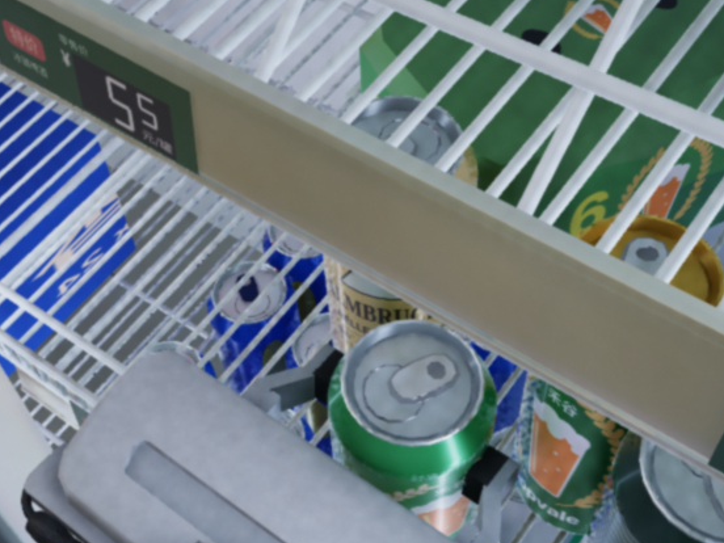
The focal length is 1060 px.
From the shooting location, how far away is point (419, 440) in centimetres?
39.6

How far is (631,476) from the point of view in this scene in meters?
0.344

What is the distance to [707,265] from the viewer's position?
1.272 ft

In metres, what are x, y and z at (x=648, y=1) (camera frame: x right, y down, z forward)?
(0.080, -0.076, 0.311)

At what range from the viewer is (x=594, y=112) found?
0.493m

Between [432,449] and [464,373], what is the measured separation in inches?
1.35

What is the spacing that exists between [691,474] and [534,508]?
0.527 feet

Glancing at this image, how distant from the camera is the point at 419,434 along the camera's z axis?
39.5 cm

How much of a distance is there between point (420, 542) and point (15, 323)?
54.5 cm

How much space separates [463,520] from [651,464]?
0.428 feet

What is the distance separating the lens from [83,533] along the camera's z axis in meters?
0.390

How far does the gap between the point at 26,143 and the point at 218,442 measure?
485 mm

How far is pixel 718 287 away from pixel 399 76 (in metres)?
0.204

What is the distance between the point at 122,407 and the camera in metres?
0.410

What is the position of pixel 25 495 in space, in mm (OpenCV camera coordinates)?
(-131, 87, 401)

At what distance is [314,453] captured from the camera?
1.315 feet

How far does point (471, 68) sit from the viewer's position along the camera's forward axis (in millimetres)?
513

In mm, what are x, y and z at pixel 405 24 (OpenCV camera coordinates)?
(21, -122, 533)
